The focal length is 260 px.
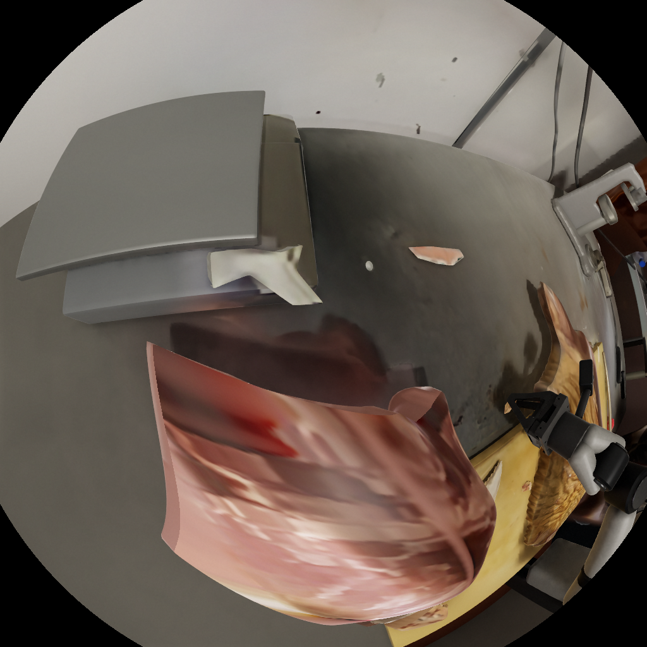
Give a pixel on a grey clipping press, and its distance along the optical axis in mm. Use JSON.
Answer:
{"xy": [577, 214], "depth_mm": 487}

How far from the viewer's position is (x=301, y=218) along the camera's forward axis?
0.838 ft

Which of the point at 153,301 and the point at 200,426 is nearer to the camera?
the point at 200,426

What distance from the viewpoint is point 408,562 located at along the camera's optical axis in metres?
0.135

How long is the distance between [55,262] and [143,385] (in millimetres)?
172

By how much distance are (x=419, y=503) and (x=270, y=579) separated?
151mm

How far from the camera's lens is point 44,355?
8.17 inches

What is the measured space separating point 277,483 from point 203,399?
84 millimetres

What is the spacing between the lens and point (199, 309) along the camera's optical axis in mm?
263

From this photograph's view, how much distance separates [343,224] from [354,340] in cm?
16.2

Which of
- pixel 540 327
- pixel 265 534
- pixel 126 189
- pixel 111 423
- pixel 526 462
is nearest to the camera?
pixel 265 534

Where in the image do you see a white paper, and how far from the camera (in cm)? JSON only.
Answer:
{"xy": [297, 292], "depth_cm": 23.0}

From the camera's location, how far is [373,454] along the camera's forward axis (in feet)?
0.536

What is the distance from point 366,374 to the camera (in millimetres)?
304

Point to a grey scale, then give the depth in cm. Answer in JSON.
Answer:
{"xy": [160, 202], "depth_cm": 18.0}

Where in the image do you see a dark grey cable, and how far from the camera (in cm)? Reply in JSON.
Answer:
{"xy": [577, 186], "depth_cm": 46.3}

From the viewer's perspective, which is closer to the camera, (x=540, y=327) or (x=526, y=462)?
(x=526, y=462)

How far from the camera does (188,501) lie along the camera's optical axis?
155 mm

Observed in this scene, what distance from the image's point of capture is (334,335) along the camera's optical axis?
30.4 centimetres

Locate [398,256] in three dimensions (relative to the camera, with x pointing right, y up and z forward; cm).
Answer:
(10.7, 9.5, 34.6)

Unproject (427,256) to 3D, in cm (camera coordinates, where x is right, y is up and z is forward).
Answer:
(15.6, 10.1, 35.2)
